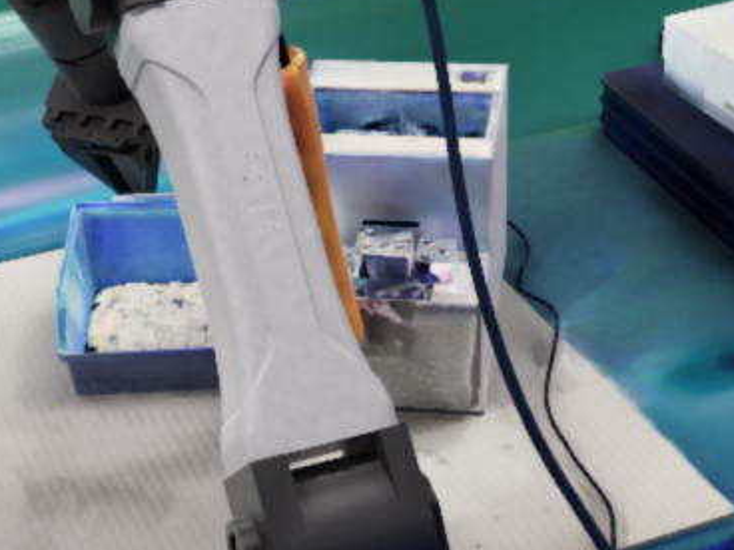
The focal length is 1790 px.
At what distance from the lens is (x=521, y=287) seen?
1.087 m

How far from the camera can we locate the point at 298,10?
1.482 meters

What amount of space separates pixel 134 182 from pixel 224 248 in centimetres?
44.9

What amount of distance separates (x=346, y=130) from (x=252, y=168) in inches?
11.59

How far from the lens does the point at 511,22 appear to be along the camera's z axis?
1.444 m

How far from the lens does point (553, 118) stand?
129.6 centimetres

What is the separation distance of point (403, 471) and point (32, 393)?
0.366m

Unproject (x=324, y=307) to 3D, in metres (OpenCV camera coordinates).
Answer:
(-0.017, 0.013, 0.722)

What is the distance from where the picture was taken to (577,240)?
45.08 inches

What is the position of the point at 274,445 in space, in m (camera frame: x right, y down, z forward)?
(-0.036, 0.067, 0.702)

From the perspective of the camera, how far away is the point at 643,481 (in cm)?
93.0

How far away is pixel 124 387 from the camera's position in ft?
3.291

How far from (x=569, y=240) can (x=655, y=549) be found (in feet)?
0.985

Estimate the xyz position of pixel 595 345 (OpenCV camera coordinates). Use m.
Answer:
(0.132, 0.041, 1.042)

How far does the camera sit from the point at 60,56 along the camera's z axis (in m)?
1.068

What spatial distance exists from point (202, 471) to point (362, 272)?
137 mm

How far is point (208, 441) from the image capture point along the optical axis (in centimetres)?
96.9
